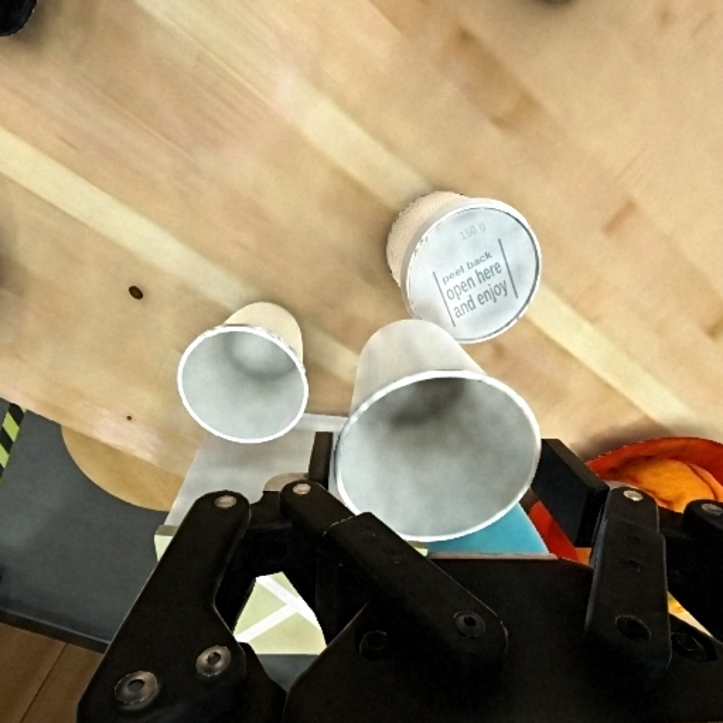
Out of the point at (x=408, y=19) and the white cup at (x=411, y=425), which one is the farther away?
point at (x=408, y=19)
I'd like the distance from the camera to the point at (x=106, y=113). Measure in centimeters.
28.9
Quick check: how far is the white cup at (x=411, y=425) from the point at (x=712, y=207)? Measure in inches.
11.4
